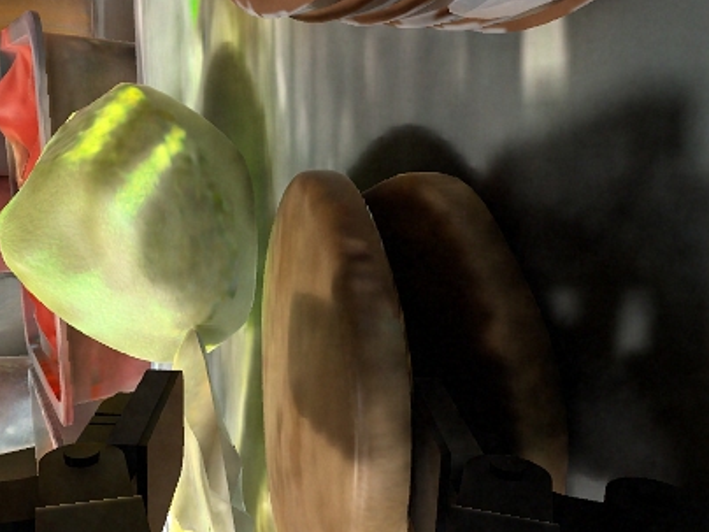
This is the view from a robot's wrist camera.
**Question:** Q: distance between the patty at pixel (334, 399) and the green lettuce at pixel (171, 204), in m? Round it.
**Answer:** 0.12

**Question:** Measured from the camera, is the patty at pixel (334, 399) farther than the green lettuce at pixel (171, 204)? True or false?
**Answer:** false

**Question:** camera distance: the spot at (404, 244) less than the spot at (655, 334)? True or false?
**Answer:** false

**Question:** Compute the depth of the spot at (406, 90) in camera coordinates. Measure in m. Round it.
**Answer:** 0.18

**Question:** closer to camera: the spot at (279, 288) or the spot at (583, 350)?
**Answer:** spot at (583, 350)

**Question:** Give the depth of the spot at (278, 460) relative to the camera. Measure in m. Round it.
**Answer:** 0.19

